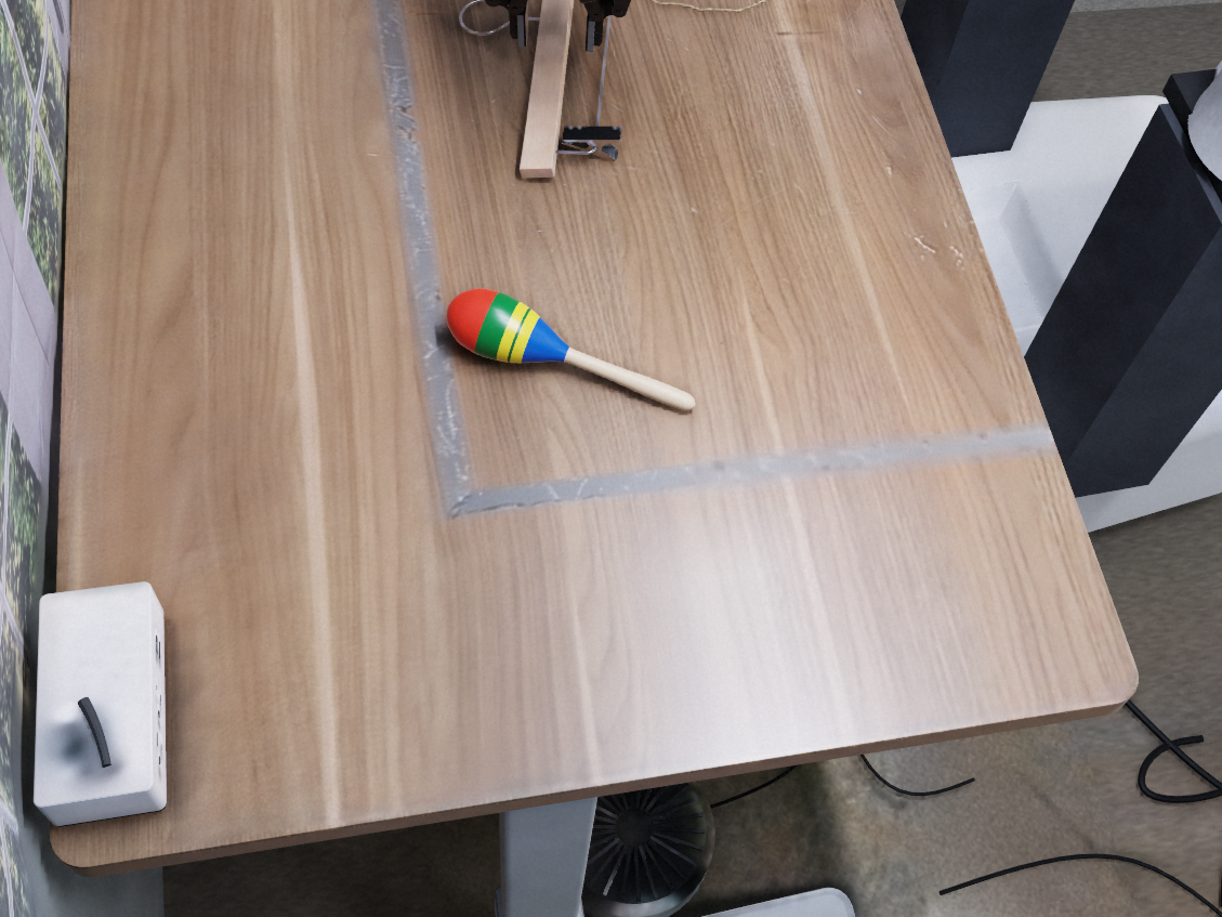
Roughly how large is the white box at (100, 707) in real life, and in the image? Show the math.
Actual size: about 14.5 cm
Opposite edges: (100, 587), (100, 820)
Apparent size = 820 - 587 = 233 px
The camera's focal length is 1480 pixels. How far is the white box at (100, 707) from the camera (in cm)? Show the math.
Distance from the camera = focal length * actual size / apparent size = 1480 * 14.5 / 233 = 92.1 cm
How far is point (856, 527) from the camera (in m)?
1.08
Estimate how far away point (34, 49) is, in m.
1.10
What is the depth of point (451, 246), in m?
1.18
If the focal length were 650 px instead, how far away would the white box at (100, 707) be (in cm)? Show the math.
Distance from the camera = focal length * actual size / apparent size = 650 * 14.5 / 233 = 40.5 cm
